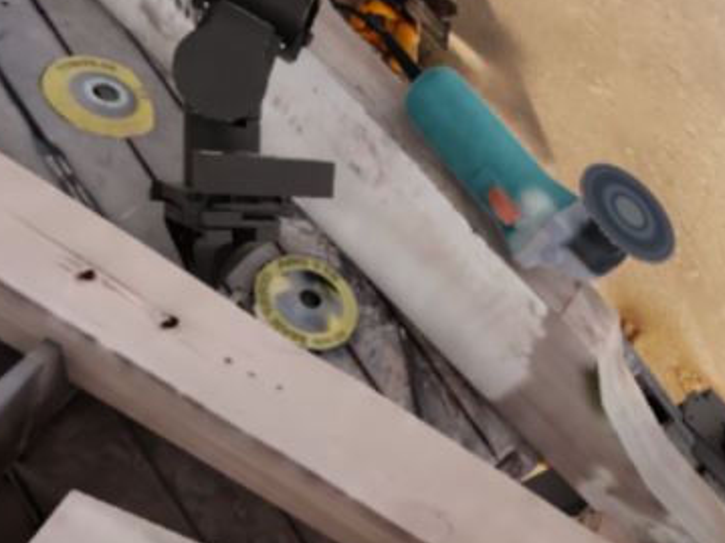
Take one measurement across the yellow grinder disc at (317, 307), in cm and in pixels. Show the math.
True size ≈ 10.9 cm
Edges: (257, 270), (355, 331)
Apparent size = sqrt((355 - 257)^2 + (331 - 270)^2) = 115 px
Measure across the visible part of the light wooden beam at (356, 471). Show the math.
True size ≈ 10.8 cm
Edges: (321, 531), (397, 404)
Apparent size = sqrt((397 - 321)^2 + (531 - 404)^2) = 148 px
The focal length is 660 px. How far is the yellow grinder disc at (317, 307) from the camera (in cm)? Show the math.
Depth = focal length * true size / apparent size = 660 * 10.9 / 115 = 62.6 cm
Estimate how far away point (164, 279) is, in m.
0.44
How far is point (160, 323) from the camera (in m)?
0.42
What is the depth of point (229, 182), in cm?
42.2
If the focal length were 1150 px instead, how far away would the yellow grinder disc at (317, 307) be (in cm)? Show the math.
Depth = focal length * true size / apparent size = 1150 * 10.9 / 115 = 109.0 cm
